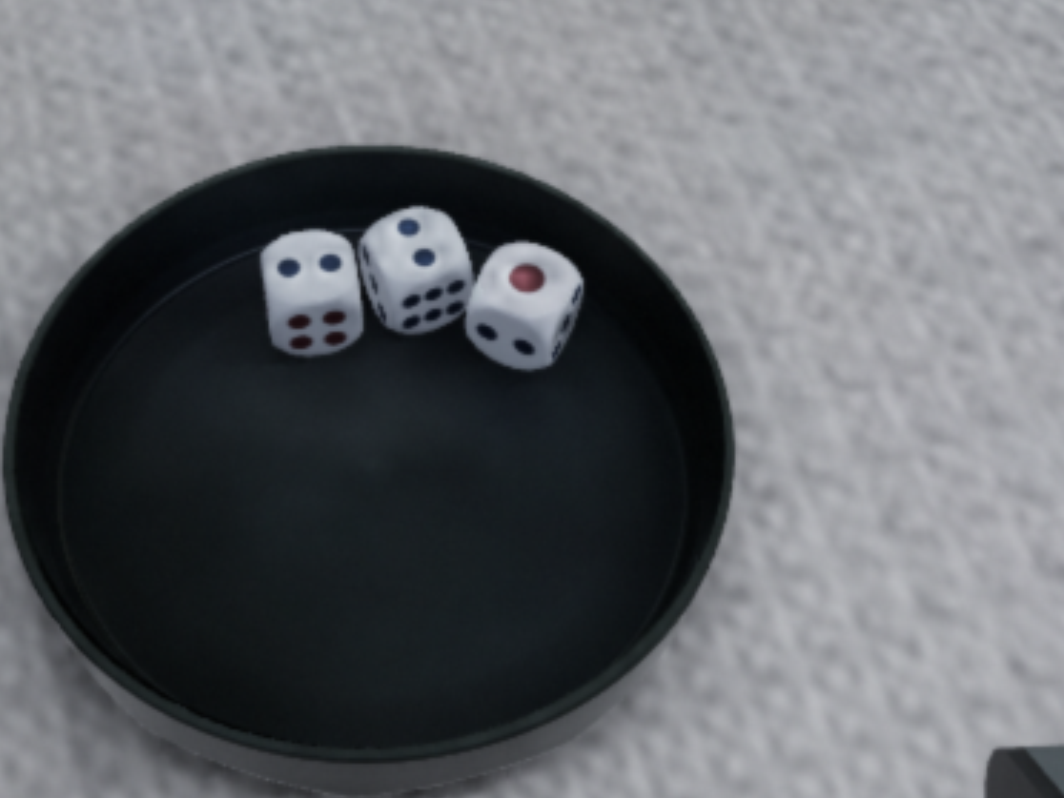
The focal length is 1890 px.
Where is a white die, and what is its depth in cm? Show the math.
Position in the image: (516, 284)
Opposite edges: (496, 360), (551, 249)
Apparent size = sqrt((551 - 496)^2 + (360 - 249)^2) = 124 px
Physical size ≈ 1.5 cm
Depth = focal length * physical size / apparent size = 1890 * 1.5 / 124 = 22.9 cm
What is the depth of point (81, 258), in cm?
24.4
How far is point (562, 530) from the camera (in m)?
0.218
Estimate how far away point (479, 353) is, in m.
0.230
